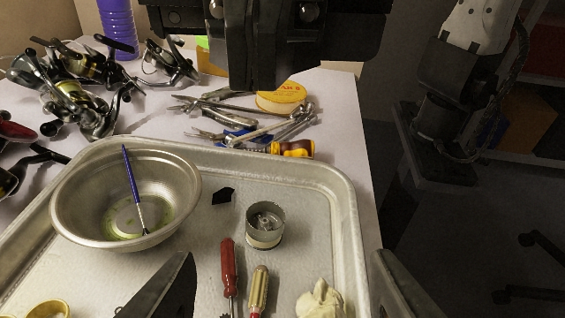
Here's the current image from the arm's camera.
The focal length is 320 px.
Query: How far does the hand have to reach forward to get level with the red handled screwdriver at <230, 249>? Use centimeters.
Result: 13.6 cm
Query: I need the approach-axis distance from the fingertips to the reel spool at <266, 228>. Use centimeters.
Result: 16.0 cm
Query: How far in front of the tool tip does the steel socket wrench at <235, 142> sit along the tool axis, ignoring sideways offset? Use centimeters.
Result: 29.7 cm
Query: How far is the point at <262, 210> from the end of the gripper fingers? Use centimeters.
Result: 24.4 cm
Query: Does the end effector need a leftward or rightward shift to align with the red handled screwdriver at <230, 249>?
Result: Left
Query: In the photo, does the steel socket wrench at <235, 142> appear to the left of the hand? Answer yes or no.
Result: Yes
Query: From the fingertips, how far forward (along the gripper axis) is the point at <239, 253>? Use centimeters.
Result: 14.3 cm
